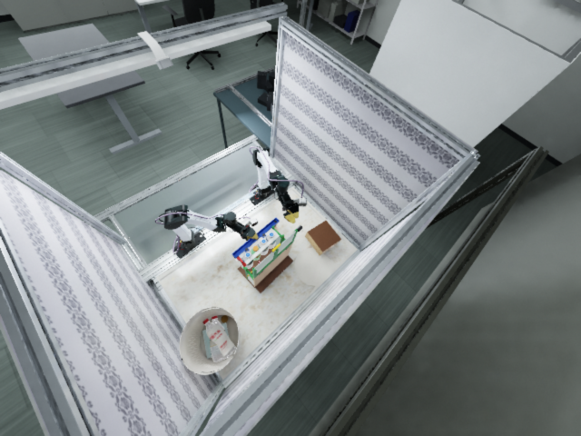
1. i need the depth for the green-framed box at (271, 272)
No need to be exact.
The camera is 141 centimetres from the green-framed box at (271, 272).
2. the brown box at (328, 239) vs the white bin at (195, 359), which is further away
That would be the brown box.
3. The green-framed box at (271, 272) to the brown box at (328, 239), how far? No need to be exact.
Best guess: 43 centimetres.
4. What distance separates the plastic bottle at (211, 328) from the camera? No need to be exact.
Estimated at 119 centimetres.
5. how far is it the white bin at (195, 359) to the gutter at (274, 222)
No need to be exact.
Best guess: 80 centimetres.
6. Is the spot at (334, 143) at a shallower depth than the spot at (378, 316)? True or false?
True
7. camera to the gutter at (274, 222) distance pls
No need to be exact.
It's about 137 centimetres away.
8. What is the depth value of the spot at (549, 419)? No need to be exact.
Estimated at 72 centimetres.
